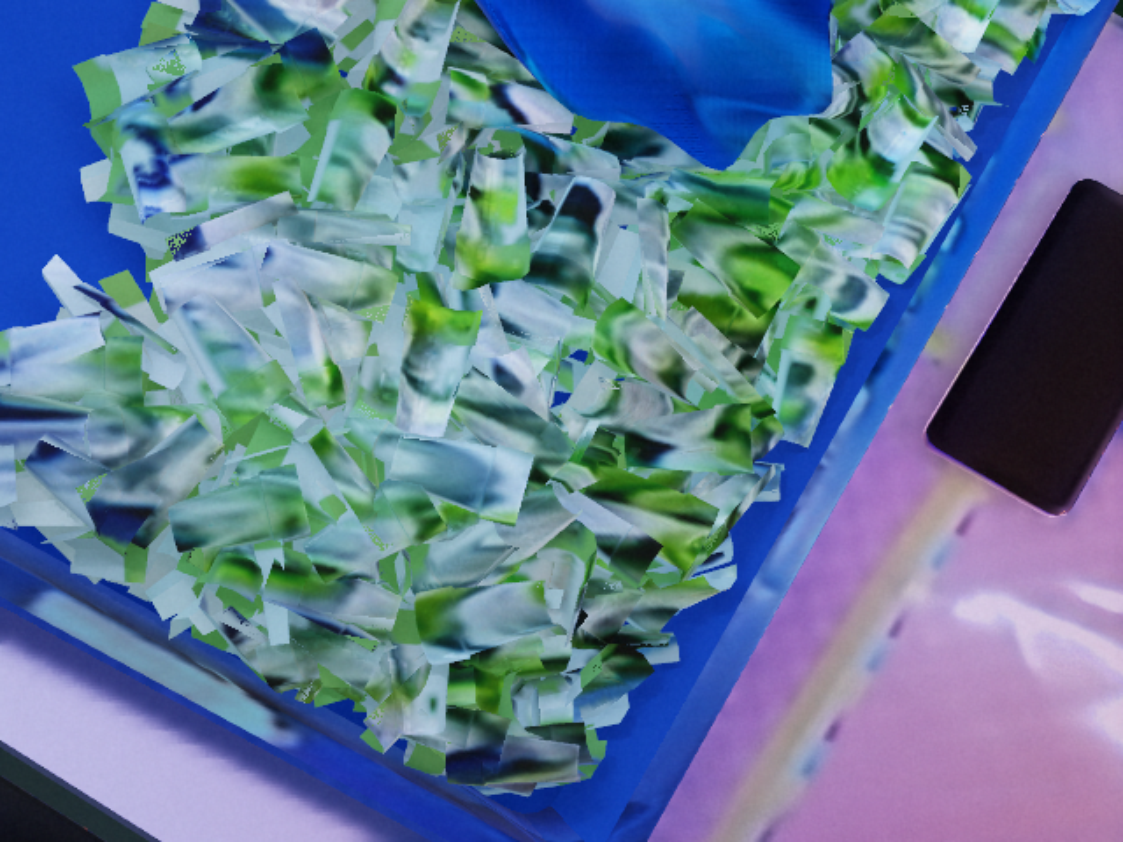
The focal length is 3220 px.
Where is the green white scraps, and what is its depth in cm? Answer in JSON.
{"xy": [879, 169], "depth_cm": 151.3}
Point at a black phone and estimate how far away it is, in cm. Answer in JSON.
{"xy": [1057, 332], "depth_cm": 159.4}
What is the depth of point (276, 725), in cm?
141.1
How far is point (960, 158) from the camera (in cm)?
157.1
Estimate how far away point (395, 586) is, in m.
1.46
